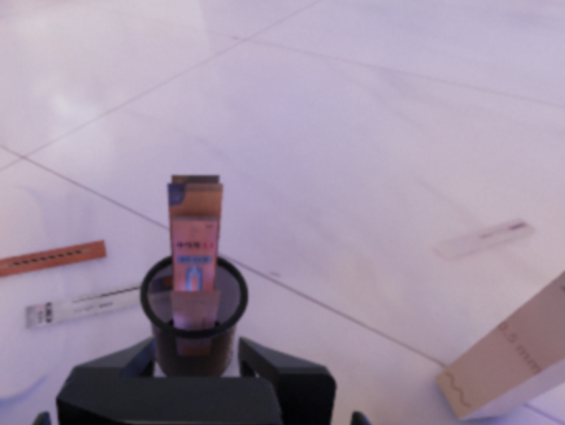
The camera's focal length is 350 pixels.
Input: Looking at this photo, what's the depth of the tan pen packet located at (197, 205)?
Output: approx. 229 mm
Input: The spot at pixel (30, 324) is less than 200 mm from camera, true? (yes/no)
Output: no
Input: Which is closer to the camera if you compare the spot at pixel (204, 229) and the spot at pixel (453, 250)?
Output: the spot at pixel (204, 229)
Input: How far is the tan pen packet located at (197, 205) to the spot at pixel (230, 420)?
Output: approx. 157 mm
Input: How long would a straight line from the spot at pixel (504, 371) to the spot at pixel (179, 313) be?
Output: approx. 262 mm
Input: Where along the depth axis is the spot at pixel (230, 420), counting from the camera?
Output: approx. 91 mm
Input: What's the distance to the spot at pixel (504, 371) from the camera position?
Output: approx. 317 mm
